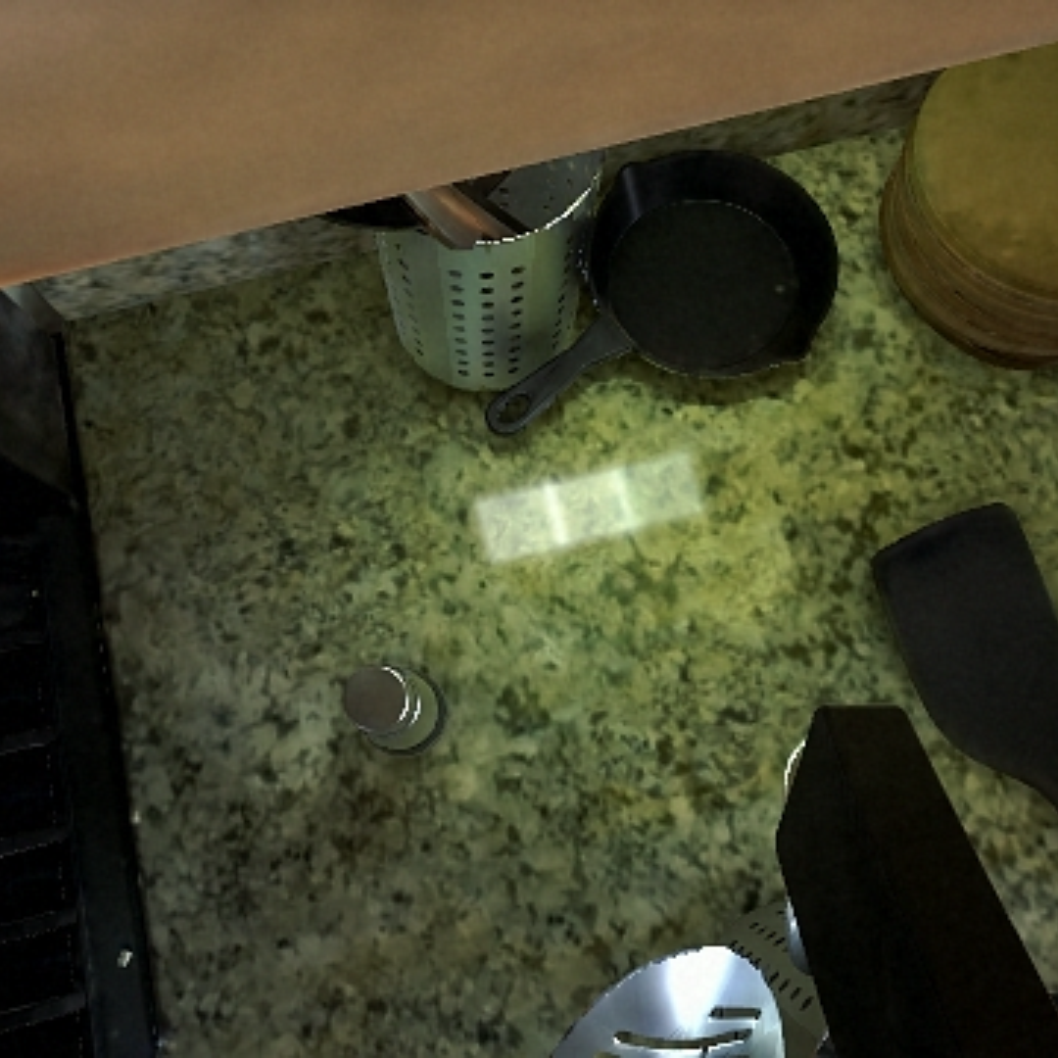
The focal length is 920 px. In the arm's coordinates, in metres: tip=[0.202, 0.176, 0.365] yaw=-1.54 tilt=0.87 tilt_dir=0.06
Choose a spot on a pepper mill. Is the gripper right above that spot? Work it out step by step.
Pepper mill: at (398, 724)
Spot straight below the gripper: (477, 748)
Gap right in the image ~ -0.033 m
Gap up in the image ~ 0.009 m
Image right, in the arm's axes = (cos(yaw), sin(yaw)) = (cos(-1.54), sin(-1.54)) = (0.031, -1.000)
Image up, in the arm's axes = (-sin(yaw), cos(yaw)) = (1.000, 0.031)
Move = gap right * image right + gap up * image up = -0.033 * (0.031, -1.000) + 0.009 * (1.000, 0.031) = (0.008, 0.033) m
Goal = tip + move = (0.202, 0.176) + (0.008, 0.033) = (0.210, 0.209) m
Length of the move = sqrt(0.008**2 + 0.033**2) = 0.034 m
Lined up (within 0.02 m)? 0.034 >= 0.02, so no
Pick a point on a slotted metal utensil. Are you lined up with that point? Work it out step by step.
Slotted metal utensil: at (680, 997)
Spot straight below the gripper: (477, 748)
Gap right in the image ~ 0.069 m
Gap up in the image ~ -0.079 m
Image right, in the arm's axes = (cos(yaw), sin(yaw)) = (cos(-1.54), sin(-1.54)) = (0.031, -1.000)
Image up, in the arm's axes = (-sin(yaw), cos(yaw)) = (1.000, 0.031)
Move = gap right * image right + gap up * image up = 0.069 * (0.031, -1.000) + (-0.079) * (1.000, 0.031) = (-0.077, -0.071) m
Goal = tip + move = (0.202, 0.176) + (-0.077, -0.071) = (0.125, 0.105) m
Length of the move = sqrt((-0.077)**2 + (-0.071)**2) = 0.105 m
Lined up (within 0.02 m)? 0.105 >= 0.02, so no
